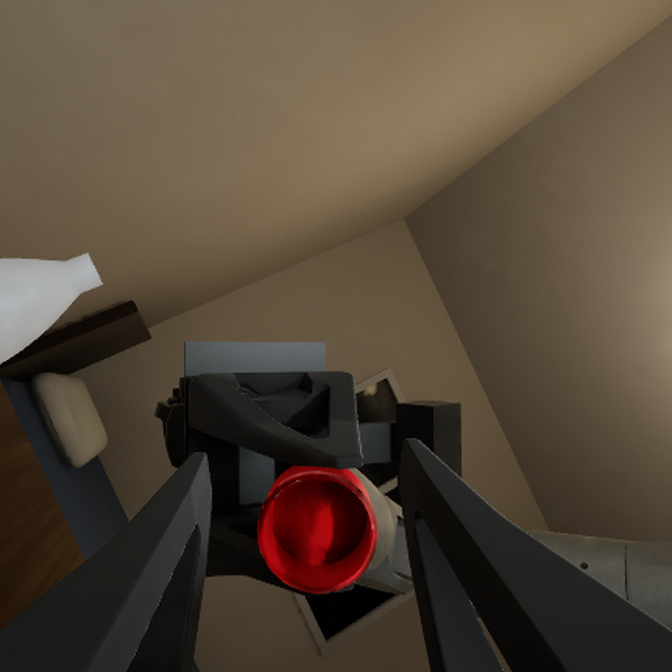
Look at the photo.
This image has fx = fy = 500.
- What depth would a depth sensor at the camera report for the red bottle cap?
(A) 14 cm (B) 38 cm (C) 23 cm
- A
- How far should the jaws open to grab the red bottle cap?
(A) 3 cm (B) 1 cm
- A
